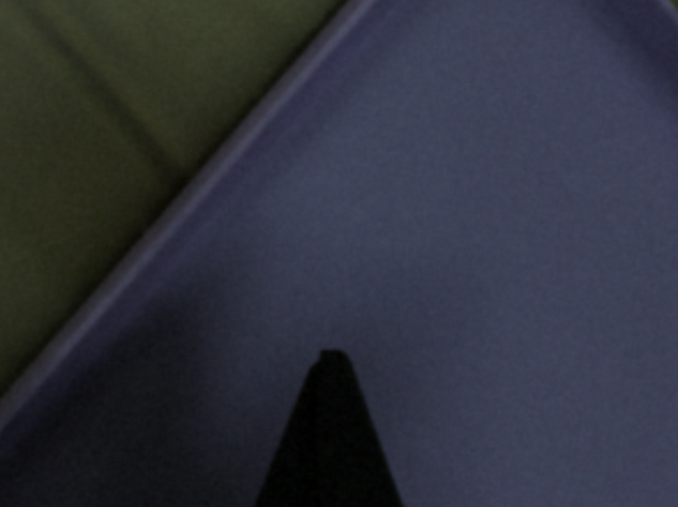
[INFO] depth reading for point (79,452): 19.5 centimetres
[INFO] depth reading for point (181,17): 19.1 centimetres
[INFO] depth reading for point (330,84): 19.9 centimetres
[INFO] depth reading for point (192,197): 18.5 centimetres
